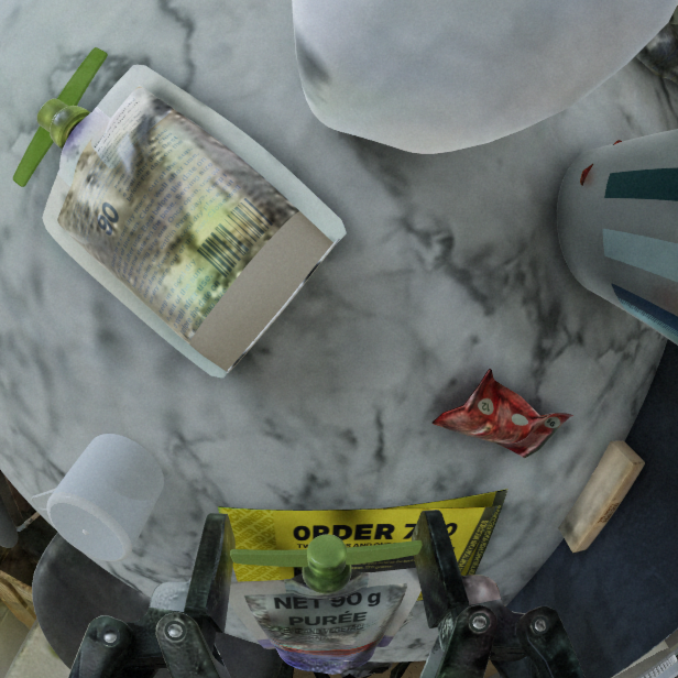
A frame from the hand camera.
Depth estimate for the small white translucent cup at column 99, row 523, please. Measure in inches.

4.2 in or so.

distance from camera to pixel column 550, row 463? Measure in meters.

Pixel column 550, row 463 sits about 0.171 m away.

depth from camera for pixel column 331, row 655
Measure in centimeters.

Depth: 13.3 cm.

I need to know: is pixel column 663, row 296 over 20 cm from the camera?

Nope

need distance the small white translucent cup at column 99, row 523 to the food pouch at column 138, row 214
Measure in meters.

Looks like 0.120 m.

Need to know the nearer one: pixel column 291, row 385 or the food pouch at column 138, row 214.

Looks like the food pouch at column 138, row 214.

